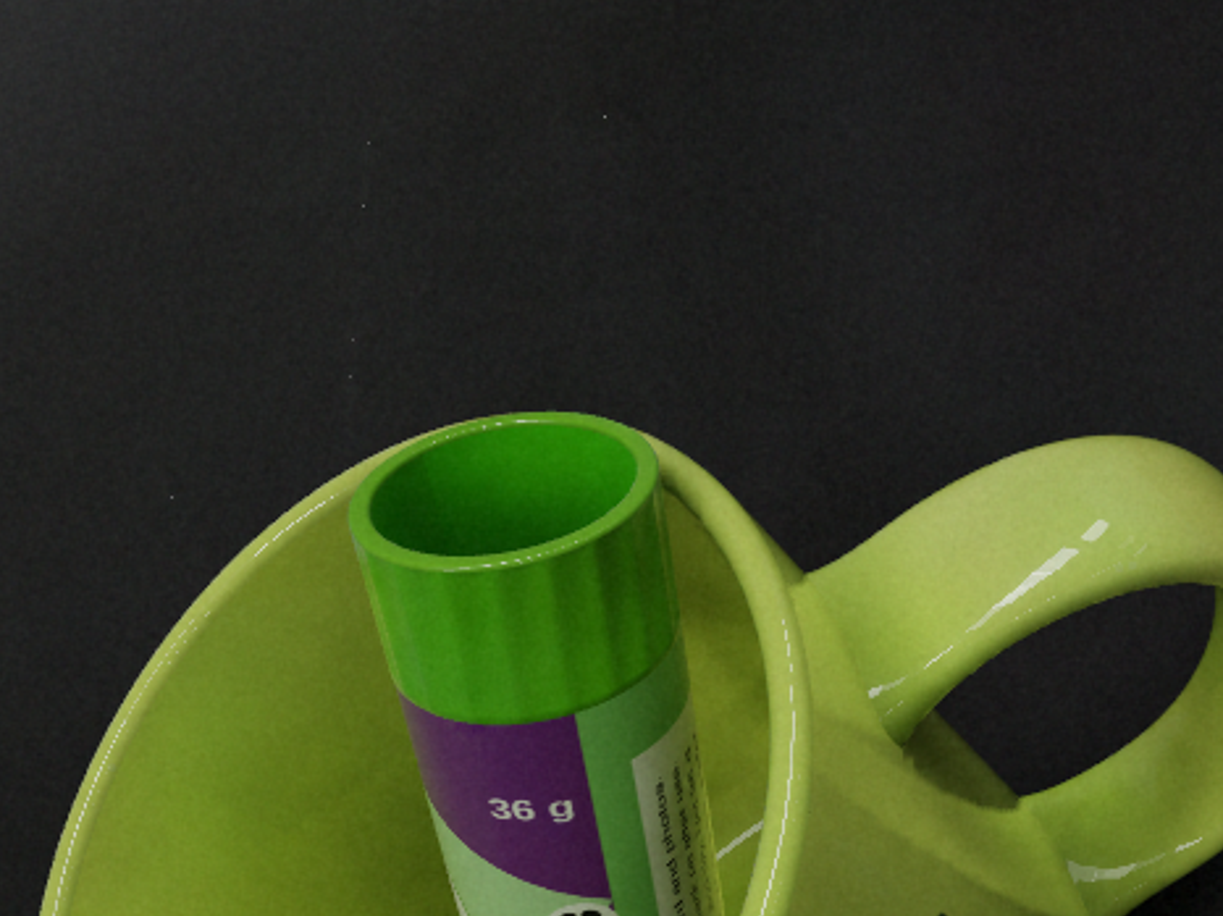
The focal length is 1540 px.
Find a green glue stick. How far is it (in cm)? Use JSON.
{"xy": [528, 573], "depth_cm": 11.9}
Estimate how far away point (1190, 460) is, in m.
0.139
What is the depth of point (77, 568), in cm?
36.3
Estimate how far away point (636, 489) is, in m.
0.125
